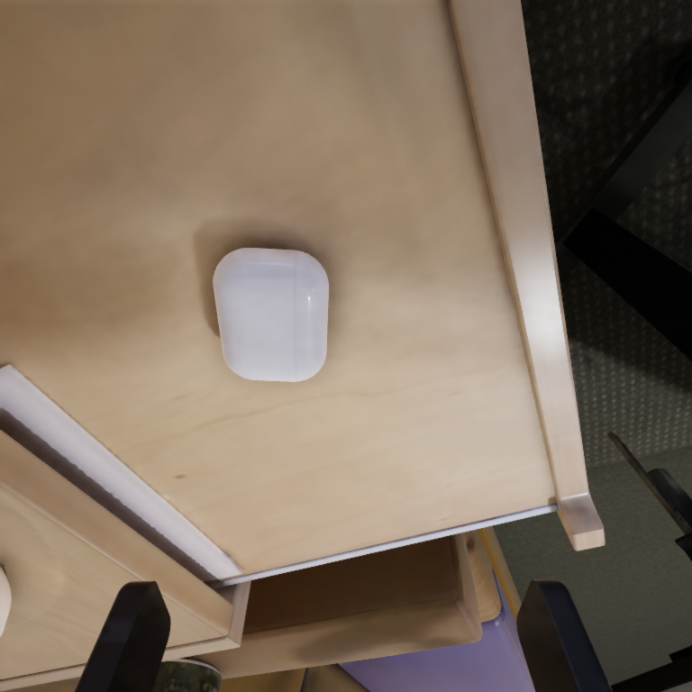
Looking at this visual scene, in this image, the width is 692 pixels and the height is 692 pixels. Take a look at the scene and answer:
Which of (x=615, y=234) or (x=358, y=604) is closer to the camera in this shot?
(x=358, y=604)

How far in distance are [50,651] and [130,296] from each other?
0.320 meters

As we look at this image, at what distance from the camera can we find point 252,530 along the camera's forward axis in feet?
0.943

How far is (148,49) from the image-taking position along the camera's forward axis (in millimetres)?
129

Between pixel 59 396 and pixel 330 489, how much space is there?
0.520ft

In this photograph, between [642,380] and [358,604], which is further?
[642,380]

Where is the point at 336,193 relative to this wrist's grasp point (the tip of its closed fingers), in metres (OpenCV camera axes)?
(-0.003, -0.112, 0.043)

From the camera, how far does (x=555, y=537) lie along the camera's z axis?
1.602 meters

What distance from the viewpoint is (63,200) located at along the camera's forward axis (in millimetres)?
156

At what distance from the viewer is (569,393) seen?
0.210m

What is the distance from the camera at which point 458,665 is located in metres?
1.025

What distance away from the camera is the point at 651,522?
5.060 ft

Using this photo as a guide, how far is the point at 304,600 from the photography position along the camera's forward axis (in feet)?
1.327

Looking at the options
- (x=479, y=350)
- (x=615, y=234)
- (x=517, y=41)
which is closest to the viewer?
(x=517, y=41)

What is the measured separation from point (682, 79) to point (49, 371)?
3.132ft

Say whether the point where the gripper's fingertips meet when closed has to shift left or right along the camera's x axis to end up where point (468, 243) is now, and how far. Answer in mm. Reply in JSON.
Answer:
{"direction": "right", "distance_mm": 50}

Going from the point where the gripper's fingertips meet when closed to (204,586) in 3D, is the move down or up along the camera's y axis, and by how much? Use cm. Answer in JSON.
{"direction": "down", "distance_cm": 11.8}

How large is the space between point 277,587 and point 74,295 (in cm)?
36.8

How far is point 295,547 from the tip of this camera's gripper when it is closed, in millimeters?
212

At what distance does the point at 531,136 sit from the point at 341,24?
71 mm

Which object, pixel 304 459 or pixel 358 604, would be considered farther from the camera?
pixel 358 604

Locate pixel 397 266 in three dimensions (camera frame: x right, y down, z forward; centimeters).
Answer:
(2.1, -3.3, 17.3)

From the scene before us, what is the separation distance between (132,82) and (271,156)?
4.8 cm

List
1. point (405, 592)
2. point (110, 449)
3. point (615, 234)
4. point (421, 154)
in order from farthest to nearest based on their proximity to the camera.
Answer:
1. point (615, 234)
2. point (405, 592)
3. point (110, 449)
4. point (421, 154)

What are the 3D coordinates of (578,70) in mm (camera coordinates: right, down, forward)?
(401, -475, 719)

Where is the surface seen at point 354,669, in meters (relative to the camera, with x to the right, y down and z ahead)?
(0.023, 0.854, 1.103)

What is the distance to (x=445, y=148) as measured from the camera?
0.480 ft
